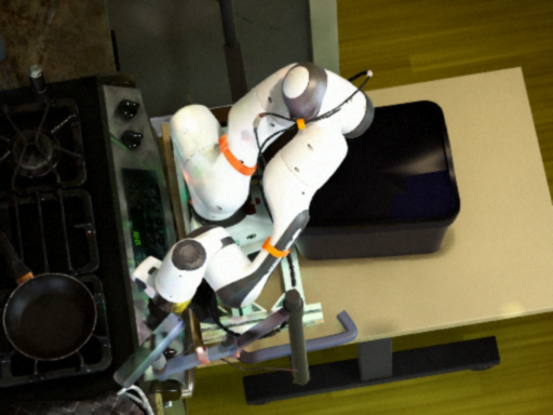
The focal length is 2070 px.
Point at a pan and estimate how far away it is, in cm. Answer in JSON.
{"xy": [40, 306], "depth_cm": 449.2}
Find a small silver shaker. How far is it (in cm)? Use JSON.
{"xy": [39, 86], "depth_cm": 475.5}
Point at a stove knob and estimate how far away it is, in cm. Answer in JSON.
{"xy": [133, 139], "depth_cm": 473.2}
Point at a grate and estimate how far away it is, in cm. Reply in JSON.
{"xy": [65, 195], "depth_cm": 463.6}
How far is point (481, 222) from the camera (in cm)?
469.6
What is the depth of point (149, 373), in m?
4.482
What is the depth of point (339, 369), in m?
5.310
